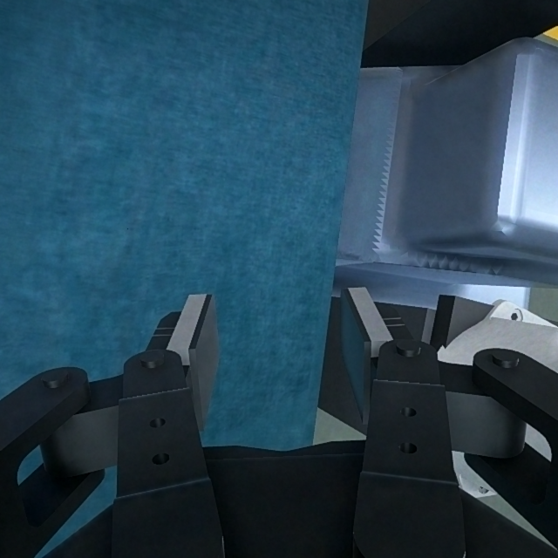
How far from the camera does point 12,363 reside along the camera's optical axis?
382mm

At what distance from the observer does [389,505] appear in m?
0.06

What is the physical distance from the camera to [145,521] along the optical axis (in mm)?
62

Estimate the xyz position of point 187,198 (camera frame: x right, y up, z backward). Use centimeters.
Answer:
(-7.2, 6.4, -42.3)

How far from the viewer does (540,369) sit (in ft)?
0.34

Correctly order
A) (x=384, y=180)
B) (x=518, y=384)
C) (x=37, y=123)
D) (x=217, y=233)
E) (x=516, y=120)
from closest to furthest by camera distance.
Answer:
(x=518, y=384) → (x=37, y=123) → (x=217, y=233) → (x=516, y=120) → (x=384, y=180)

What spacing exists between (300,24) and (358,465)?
0.44m

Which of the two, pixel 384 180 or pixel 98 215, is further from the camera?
pixel 384 180

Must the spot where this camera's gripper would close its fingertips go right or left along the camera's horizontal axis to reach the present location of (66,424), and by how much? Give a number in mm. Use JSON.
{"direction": "left", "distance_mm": 42}

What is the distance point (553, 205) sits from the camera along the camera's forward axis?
1.700ft

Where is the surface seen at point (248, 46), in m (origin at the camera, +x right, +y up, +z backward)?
(-0.025, 0.190, -0.438)

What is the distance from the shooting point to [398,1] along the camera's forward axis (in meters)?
0.71

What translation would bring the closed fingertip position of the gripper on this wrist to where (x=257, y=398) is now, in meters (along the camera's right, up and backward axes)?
(-0.018, -0.085, -0.294)

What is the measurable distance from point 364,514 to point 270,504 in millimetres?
18

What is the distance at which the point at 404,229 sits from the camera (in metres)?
0.64

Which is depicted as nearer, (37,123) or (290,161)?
(37,123)

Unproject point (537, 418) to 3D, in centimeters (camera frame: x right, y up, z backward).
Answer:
(4.5, -2.4, -9.3)

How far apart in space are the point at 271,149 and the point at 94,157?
141 millimetres

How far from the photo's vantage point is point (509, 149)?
0.51 meters

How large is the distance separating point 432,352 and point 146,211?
335mm

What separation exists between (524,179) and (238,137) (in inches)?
10.78

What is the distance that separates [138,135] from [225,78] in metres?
0.09

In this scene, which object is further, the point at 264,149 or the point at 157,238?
the point at 264,149

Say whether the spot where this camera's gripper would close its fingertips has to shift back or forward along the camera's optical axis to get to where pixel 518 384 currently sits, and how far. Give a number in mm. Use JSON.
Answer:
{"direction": "back", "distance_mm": 54}

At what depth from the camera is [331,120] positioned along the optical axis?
0.47 m

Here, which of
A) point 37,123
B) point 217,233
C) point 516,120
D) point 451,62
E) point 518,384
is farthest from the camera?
point 451,62

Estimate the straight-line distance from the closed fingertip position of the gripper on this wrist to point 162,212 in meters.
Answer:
0.29
